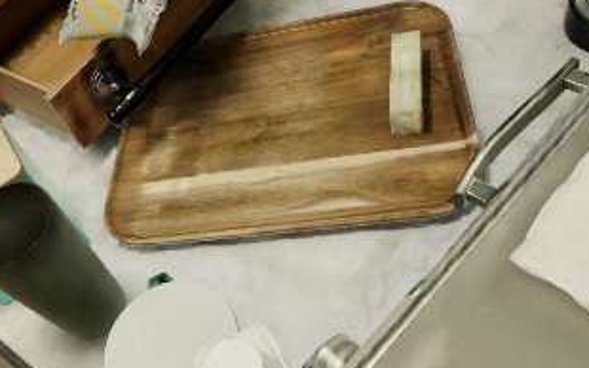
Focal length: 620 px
I need to know: is the surface at (x=54, y=122) nearer the camera than the dark round container at (x=16, y=247) is?
[A] Yes [B] No
[B]
Estimate the camera's range to the surface at (x=107, y=211).
[A] 67.1 centimetres [B] 46.0 centimetres
[A]
Please determine whether the surface at (x=274, y=331) is closer to the camera than the surface at (x=122, y=54).
[A] No [B] Yes
[B]
I'm trying to tell which is farther from the camera, the surface at (x=33, y=217) or the surface at (x=12, y=122).
[A] the surface at (x=12, y=122) [B] the surface at (x=33, y=217)
[A]
How much is the distance from the surface at (x=109, y=92) to the surface at (x=122, y=54)?
[A] 3.5 centimetres [B] 5.2 centimetres [C] 7.6 centimetres [D] 11.1 centimetres
[B]
Need depth of the surface at (x=109, y=92) from the camera.
[A] 262.6 centimetres [B] 107.6 centimetres [C] 68.9 centimetres [D] 168.1 centimetres
[C]
distance the dark round container at (x=16, y=247) and the surface at (x=33, y=217)
[A] 6.4 centimetres [B] 1.9 centimetres [C] 11.7 centimetres [D] 3.5 centimetres
[D]
